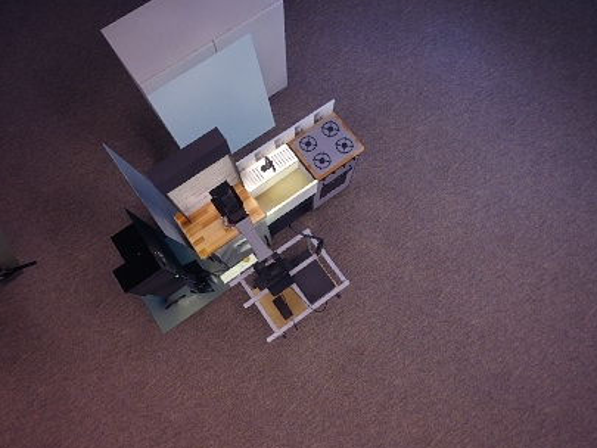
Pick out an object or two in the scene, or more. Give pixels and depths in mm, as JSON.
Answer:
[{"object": "oven", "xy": [326, 192], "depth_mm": 2201}]

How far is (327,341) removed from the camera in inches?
83.01

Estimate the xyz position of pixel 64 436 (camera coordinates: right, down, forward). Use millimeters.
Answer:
(-1389, 1262, 1941)

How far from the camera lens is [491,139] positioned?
8.246 ft

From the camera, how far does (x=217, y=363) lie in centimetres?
206.8

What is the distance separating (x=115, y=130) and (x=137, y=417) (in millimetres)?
1964

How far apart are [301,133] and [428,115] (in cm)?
113.5

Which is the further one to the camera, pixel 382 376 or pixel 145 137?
pixel 145 137

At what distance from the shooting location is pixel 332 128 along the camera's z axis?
193.4 centimetres

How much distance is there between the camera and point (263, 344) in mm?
2103

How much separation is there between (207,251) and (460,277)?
1568 mm

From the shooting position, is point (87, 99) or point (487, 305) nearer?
point (487, 305)

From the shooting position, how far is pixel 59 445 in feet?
6.32

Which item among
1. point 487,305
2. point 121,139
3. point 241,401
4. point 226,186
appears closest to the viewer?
point 226,186

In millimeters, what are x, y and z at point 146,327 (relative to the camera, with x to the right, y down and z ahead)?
(-958, 656, 2130)

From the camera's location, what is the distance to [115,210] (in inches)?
93.19

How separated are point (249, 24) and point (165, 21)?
0.45 m

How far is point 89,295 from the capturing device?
2.19 metres
